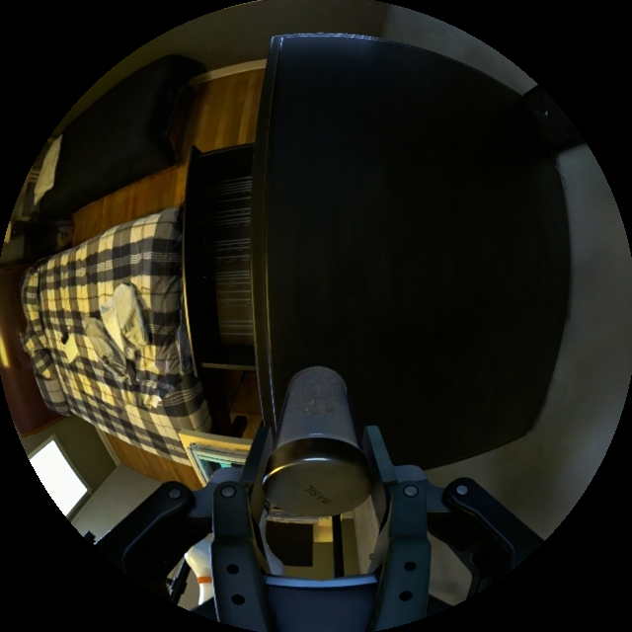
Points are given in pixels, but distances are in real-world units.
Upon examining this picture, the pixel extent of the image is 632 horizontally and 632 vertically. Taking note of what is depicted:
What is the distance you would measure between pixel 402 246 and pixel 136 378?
4.246 feet

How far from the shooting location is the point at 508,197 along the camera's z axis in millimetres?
173

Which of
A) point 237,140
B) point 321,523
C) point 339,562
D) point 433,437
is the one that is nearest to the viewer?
point 433,437

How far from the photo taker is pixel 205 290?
21.67 inches

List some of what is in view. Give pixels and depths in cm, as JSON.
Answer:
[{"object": "crumpled grey cloth", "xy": [101, 343], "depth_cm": 77.7}, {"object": "crumpled clothes", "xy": [125, 337], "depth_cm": 75.2}, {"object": "clear jar", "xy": [314, 394], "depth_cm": 11.0}]

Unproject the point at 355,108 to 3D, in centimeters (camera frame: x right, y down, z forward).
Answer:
(4.3, -22.4, 16.1)

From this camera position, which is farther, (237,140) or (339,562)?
(237,140)

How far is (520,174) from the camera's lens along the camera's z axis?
16.3 centimetres

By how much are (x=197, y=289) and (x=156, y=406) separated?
2.846 feet

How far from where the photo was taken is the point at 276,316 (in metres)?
0.209

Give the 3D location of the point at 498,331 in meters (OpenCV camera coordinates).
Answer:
(0.225, 0.019, 0.208)

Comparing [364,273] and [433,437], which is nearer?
[364,273]

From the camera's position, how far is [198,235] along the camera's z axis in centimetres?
49.0

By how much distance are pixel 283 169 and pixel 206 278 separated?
46.3cm

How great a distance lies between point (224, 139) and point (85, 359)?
1.824 metres

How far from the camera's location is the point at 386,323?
8.20 inches

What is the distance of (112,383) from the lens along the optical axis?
88.8cm

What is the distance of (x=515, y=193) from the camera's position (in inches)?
6.71
